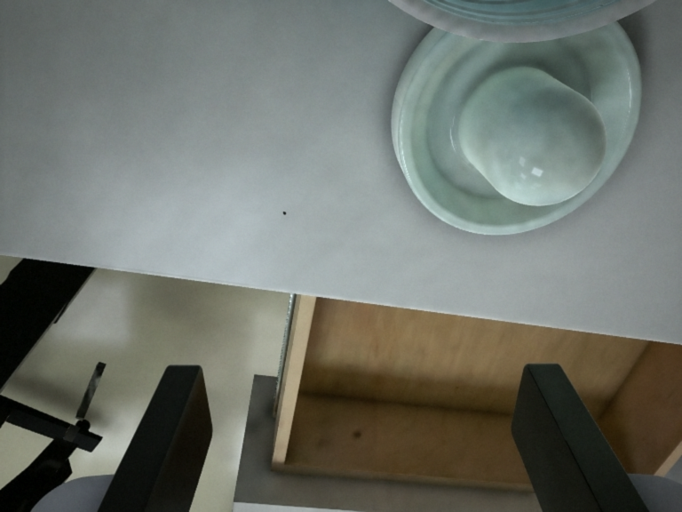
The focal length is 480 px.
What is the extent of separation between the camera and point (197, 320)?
4.442 feet

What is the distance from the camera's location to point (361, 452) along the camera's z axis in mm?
483

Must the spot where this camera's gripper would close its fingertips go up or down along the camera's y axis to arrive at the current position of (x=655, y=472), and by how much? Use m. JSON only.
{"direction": "down", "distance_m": 0.188}

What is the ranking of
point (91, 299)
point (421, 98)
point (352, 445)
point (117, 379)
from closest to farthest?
1. point (421, 98)
2. point (352, 445)
3. point (91, 299)
4. point (117, 379)

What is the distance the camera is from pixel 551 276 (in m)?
0.263

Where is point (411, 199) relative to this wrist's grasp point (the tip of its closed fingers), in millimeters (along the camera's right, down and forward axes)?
(30, -56, 121)

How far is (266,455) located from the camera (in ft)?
1.552

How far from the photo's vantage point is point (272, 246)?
0.813ft

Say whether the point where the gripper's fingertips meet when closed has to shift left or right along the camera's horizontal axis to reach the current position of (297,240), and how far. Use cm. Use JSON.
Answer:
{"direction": "left", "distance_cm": 2.7}

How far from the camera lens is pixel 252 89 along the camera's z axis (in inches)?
8.18

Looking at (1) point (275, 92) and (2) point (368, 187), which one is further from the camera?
(2) point (368, 187)

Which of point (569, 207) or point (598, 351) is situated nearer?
point (569, 207)

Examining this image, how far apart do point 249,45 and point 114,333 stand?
53.26 inches

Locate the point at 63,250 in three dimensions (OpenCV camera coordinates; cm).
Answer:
(-14.1, -0.3, 24.5)

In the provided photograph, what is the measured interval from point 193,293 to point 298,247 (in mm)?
1129

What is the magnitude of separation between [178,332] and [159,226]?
1.217m

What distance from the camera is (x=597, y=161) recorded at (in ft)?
0.535

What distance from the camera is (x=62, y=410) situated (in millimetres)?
1518

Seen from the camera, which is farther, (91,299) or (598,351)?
(91,299)

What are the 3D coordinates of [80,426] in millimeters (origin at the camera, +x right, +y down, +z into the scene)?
(-818, 534, 1513)

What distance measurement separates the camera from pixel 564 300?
27.2cm

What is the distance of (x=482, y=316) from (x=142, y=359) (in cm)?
135.2

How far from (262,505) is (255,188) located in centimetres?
32.6

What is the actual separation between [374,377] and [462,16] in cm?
47.0

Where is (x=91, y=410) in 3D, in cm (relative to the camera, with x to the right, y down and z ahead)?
(-78.9, 48.7, 152.2)

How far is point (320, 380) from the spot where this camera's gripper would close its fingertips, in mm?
424

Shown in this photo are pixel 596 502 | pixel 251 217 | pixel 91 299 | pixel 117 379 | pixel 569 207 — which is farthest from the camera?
pixel 117 379
